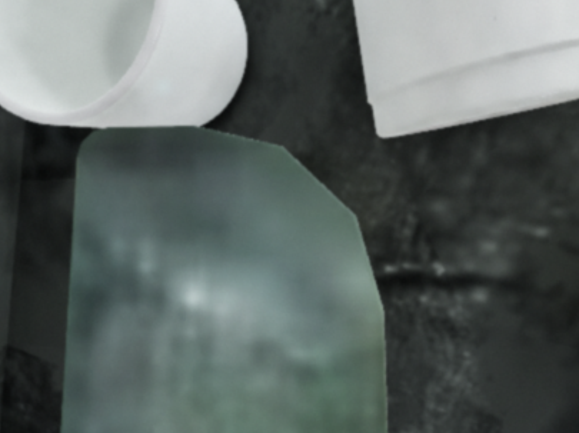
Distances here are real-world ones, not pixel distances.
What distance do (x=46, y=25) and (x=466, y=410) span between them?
247 millimetres

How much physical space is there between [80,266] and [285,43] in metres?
0.148

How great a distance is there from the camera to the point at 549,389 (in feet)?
0.639

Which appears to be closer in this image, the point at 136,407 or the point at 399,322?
the point at 136,407

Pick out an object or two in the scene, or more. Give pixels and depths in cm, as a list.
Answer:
- sponge (283,320): 8.6 cm

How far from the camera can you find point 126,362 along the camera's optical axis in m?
0.083

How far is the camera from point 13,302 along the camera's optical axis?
0.245m

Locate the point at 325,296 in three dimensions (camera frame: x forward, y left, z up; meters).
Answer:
(0.087, -0.007, -0.016)

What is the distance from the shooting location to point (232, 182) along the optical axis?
0.090 m

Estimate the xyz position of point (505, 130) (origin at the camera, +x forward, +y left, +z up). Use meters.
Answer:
(0.185, -0.086, 0.034)

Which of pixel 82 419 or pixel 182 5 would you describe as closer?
pixel 82 419

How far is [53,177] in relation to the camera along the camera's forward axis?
228mm

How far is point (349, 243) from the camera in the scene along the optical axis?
0.089 metres

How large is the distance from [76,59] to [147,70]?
0.084m

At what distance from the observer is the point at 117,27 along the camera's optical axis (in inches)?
7.86

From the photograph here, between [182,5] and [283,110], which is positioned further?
[283,110]

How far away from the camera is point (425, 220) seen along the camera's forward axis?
0.640 ft

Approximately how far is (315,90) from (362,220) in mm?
63
